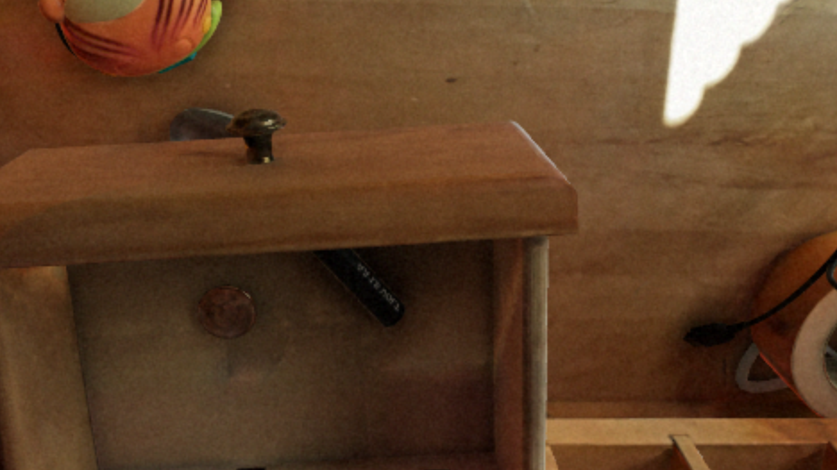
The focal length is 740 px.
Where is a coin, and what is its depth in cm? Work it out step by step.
Pixel: (238, 313)
Edge pixels: (198, 311), (257, 311)
Apparent size = 257 - 198 = 59 px
Physical size: about 2.4 cm
Depth = focal length * physical size / apparent size = 740 * 2.4 / 59 = 30.1 cm
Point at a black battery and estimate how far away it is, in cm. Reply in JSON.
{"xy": [374, 295], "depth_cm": 28.9}
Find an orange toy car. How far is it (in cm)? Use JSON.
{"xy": [106, 13], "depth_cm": 37.1}
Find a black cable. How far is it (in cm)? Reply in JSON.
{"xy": [700, 336], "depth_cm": 49.2}
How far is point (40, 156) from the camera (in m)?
0.288
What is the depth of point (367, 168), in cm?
24.7
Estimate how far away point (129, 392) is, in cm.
31.7
